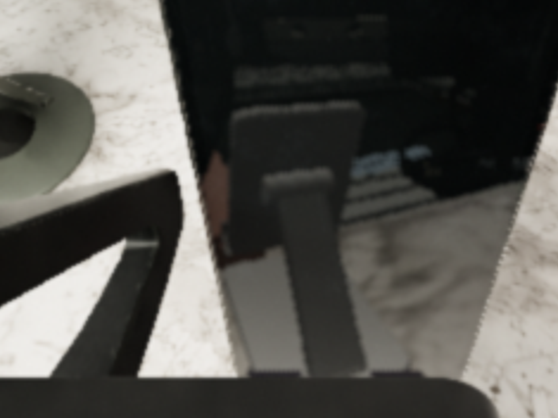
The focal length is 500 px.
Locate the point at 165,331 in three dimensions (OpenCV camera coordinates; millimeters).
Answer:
(-43, 47, 230)

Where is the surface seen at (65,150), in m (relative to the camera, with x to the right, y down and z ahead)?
(-0.100, -0.032, 0.266)

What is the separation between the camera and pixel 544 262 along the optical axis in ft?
0.725

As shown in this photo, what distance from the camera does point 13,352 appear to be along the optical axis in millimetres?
234

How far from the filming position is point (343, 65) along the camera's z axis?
0.086 meters

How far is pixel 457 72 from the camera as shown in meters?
0.084

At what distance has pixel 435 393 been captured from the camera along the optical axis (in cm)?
2.9

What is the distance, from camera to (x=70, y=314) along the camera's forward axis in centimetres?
23.7

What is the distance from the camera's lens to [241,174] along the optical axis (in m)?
0.108

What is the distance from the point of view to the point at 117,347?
9.5cm

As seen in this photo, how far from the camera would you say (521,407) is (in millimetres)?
200

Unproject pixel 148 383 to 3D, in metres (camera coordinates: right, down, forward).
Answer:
(-0.007, 0.009, 0.032)
